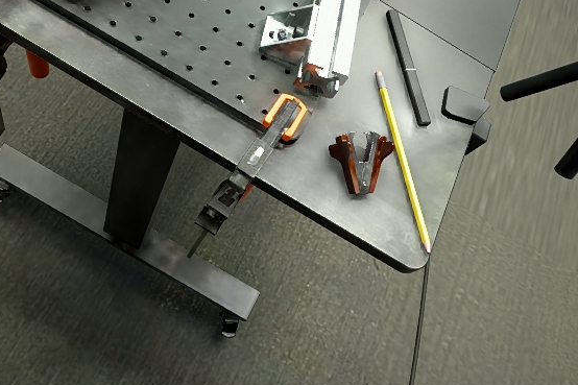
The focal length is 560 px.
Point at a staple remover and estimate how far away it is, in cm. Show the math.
Location: (362, 184)
Opposite edges: (328, 146), (379, 170)
Size in the image = sqrt((379 - 328)^2 + (170 - 146)^2) = 56 px
Actual size: about 5.0 cm
Depth = focal length * actual size / size in the image = 560 * 5.0 / 56 = 50.0 cm
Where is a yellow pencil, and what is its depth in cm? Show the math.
Location: (403, 166)
Opposite edges: (377, 71), (429, 256)
Size in the image = sqrt((429 - 377)^2 + (256 - 71)^2) = 192 px
Actual size: about 18.6 cm
Depth = focal length * actual size / size in the image = 560 * 18.6 / 192 = 54.2 cm
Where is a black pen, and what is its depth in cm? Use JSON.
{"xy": [413, 87], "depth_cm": 55.4}
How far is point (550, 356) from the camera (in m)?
1.377
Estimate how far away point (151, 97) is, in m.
0.482
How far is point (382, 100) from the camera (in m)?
0.545
